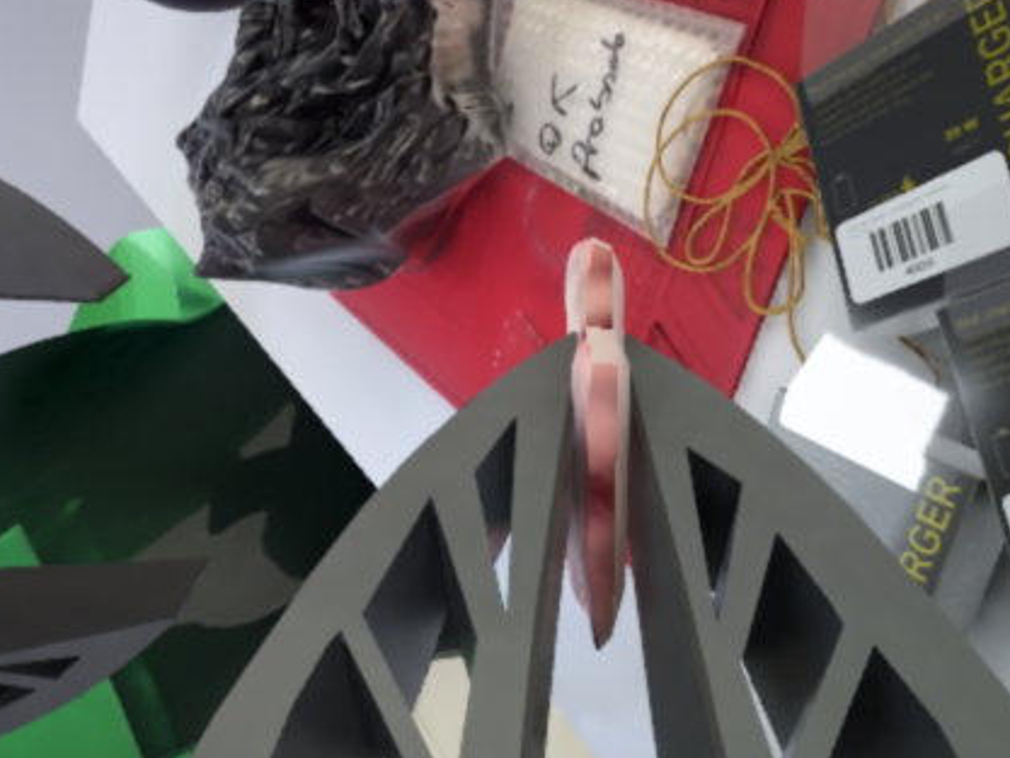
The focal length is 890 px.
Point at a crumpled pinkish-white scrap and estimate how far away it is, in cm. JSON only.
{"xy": [606, 575], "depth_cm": 8.0}
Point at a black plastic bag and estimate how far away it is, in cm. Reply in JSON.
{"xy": [291, 192], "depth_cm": 42.9}
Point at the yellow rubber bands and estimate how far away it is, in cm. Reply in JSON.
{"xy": [783, 221], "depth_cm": 34.1}
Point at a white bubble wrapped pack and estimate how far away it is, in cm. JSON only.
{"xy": [560, 85], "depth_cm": 43.9}
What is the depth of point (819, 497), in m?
0.075
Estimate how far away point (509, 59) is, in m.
0.474
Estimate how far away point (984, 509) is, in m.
0.261
